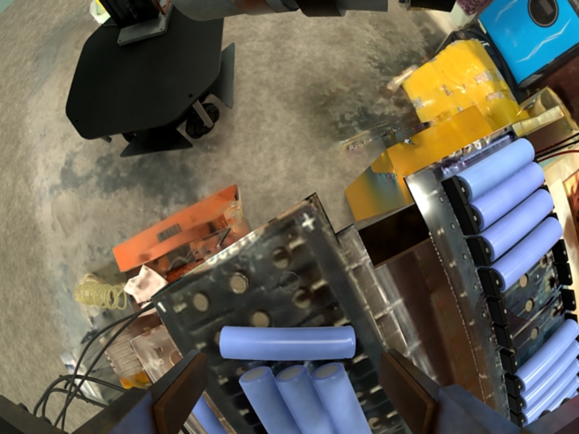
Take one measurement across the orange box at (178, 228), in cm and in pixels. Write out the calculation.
Real size ≈ 7.8 cm
Opposite edges: (172, 215), (187, 245)
Size in pixels = √((187 - 172)² + (245 - 215)²) = 34 px
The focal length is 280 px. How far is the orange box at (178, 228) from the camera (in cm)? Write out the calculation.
Depth = focal length · real size / size in pixels = 280 · 7.8 / 34 = 64.2 cm
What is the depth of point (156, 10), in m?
0.589
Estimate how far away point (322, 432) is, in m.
0.120
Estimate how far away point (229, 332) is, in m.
0.130
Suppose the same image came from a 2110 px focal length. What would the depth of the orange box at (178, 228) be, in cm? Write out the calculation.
Depth = focal length · real size / size in pixels = 2110 · 7.8 / 34 = 484.1 cm
